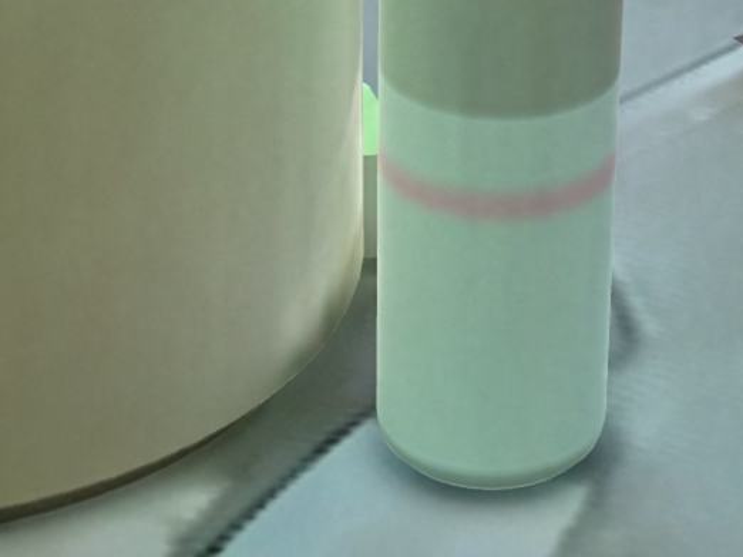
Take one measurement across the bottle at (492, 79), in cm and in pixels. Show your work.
Physical size ≈ 6.3 cm
Edge pixels: (378, 79), (620, 81)
Apparent size = √((620 - 378)² + (81 - 79)²) = 242 px
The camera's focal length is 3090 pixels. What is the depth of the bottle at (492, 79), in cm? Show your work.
Distance = focal length · physical size / apparent size = 3090 · 6.3 / 242 = 80.4 cm
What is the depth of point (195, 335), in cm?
82.6
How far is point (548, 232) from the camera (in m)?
0.814
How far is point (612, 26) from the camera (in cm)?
80.6
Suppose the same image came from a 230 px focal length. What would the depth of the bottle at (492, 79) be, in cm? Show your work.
Distance = focal length · physical size / apparent size = 230 · 6.3 / 242 = 6.0 cm
